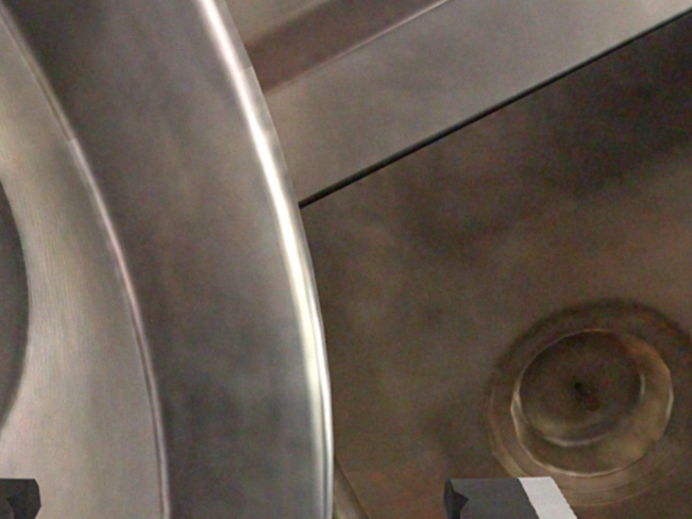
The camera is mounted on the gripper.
Looking through the camera, point (296, 44) is about 19.5 cm away.
Of point (225, 30) and the sink drain located at (607, 402), the camera is farther from the sink drain located at (607, 402).
In camera coordinates, point (425, 427) has a depth of 43.1 cm.
For point (347, 140) versus point (382, 454), the deeper object is point (382, 454).
Looking through the camera, point (166, 338) is about 10.3 cm away.
